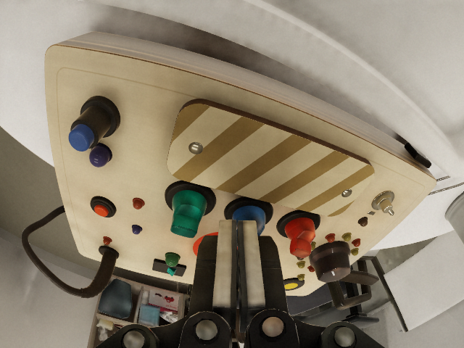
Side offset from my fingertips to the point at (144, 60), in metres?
left: 0.029
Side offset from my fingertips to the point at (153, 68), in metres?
left: 0.027
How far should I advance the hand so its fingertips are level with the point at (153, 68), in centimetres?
0.8
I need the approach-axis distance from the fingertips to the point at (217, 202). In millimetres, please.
16
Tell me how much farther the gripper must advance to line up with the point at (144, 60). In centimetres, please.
0.8
